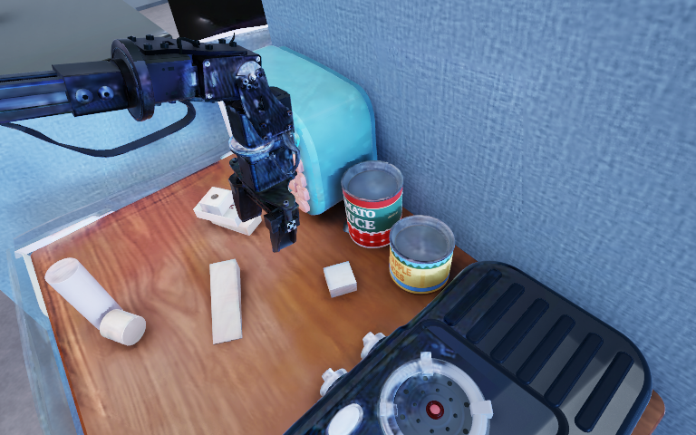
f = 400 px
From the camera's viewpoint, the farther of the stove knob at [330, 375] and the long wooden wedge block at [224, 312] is the long wooden wedge block.
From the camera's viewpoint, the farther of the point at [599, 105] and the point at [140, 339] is the point at [140, 339].
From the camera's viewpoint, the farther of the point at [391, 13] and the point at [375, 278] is the point at [375, 278].
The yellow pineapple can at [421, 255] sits 40.6 cm from the camera.
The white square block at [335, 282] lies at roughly 43.0 cm from the camera.
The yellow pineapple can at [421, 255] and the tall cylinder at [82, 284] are 32.8 cm apart.
